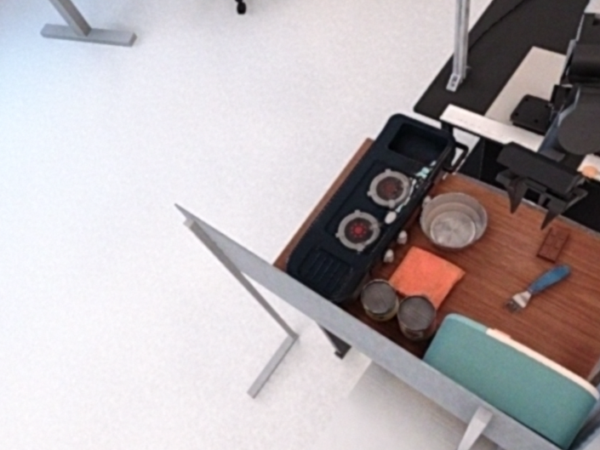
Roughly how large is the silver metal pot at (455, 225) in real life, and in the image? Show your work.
Actual span ≈ 12.2 cm
Edges: (431, 242), (475, 199)
Span in pixels = √((475 − 431)² + (242 − 199)²) = 62 px
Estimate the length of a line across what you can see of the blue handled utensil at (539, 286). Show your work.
Actual span ≈ 13.3 cm
Edges: (507, 310), (568, 266)
Span in pixels = √((568 − 507)² + (310 − 266)²) = 75 px
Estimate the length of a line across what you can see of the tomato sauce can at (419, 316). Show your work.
Actual span ≈ 6.4 cm
Edges: (399, 322), (435, 313)
Span in pixels = √((435 − 399)² + (322 − 313)²) = 37 px
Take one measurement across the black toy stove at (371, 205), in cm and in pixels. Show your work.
Actual span ≈ 16.6 cm
Edges: (341, 184), (406, 230)
Span in pixels = √((406 − 341)² + (230 − 184)²) = 80 px
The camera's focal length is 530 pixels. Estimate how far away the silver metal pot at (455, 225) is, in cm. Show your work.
Distance = focal length × actual span / span in pixels = 530 × 12.2 / 62 = 104.3 cm
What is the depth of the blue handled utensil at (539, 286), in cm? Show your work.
Distance = focal length × actual span / span in pixels = 530 × 13.3 / 75 = 94.0 cm
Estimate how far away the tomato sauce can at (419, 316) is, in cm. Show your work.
Distance = focal length × actual span / span in pixels = 530 × 6.4 / 37 = 91.7 cm
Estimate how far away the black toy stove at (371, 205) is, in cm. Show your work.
Distance = focal length × actual span / span in pixels = 530 × 16.6 / 80 = 110.0 cm
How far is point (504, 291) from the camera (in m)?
0.975
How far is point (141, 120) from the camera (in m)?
2.479
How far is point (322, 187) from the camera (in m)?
2.020
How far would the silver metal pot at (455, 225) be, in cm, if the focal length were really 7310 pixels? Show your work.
Distance = focal length × actual span / span in pixels = 7310 × 12.2 / 62 = 1438.4 cm
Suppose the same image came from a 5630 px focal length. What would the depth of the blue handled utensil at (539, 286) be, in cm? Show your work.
Distance = focal length × actual span / span in pixels = 5630 × 13.3 / 75 = 998.4 cm
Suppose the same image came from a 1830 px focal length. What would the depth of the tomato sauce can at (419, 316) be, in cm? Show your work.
Distance = focal length × actual span / span in pixels = 1830 × 6.4 / 37 = 316.5 cm
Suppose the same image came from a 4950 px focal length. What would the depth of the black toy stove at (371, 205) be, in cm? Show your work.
Distance = focal length × actual span / span in pixels = 4950 × 16.6 / 80 = 1027.1 cm
